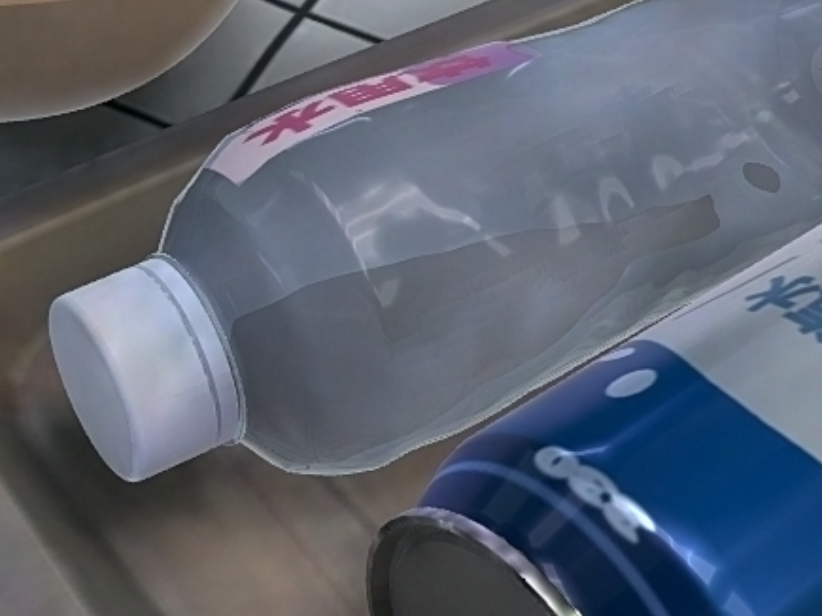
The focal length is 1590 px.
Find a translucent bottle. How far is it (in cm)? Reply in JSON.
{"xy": [656, 189], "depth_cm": 25.8}
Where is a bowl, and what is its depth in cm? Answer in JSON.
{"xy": [53, 36], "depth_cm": 25.7}
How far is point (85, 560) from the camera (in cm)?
23.7
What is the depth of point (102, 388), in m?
0.23
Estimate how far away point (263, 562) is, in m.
0.25
